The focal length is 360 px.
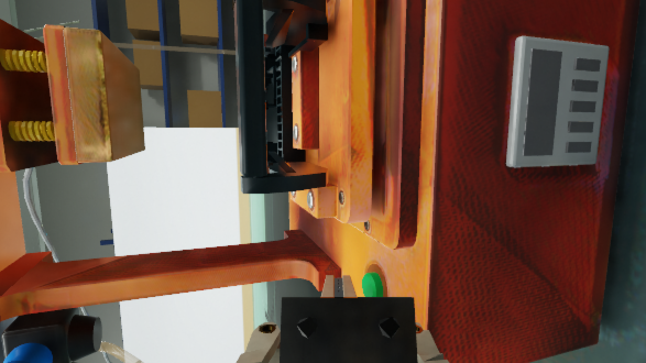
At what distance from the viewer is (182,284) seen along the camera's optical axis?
24.8 cm

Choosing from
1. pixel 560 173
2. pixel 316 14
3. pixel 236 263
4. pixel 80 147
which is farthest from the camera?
pixel 236 263

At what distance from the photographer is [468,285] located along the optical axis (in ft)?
0.522

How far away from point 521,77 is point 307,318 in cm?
13.4

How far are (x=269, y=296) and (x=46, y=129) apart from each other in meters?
1.243

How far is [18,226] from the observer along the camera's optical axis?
280 mm

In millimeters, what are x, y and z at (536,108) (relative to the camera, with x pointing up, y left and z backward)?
(31, -90, -152)

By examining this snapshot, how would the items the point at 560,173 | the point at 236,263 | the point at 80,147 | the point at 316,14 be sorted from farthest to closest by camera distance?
the point at 236,263 > the point at 80,147 > the point at 560,173 > the point at 316,14

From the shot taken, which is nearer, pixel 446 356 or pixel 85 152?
pixel 446 356

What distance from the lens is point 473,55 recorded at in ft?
0.475

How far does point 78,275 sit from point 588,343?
1.019 ft

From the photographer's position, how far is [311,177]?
14.6cm

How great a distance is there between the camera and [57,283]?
23.2 centimetres

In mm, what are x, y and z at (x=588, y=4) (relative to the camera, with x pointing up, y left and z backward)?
(78, -118, -160)

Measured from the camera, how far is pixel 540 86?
0.151 m

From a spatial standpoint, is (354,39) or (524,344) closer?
(354,39)

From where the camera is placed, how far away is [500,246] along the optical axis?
6.39 inches

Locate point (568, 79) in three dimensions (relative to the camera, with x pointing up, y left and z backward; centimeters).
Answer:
(4.4, -10.7, -15.6)

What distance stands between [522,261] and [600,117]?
7.6 cm

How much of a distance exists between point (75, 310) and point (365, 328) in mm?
279

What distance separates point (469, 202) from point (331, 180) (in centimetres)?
6.3

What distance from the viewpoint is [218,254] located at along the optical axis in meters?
0.284
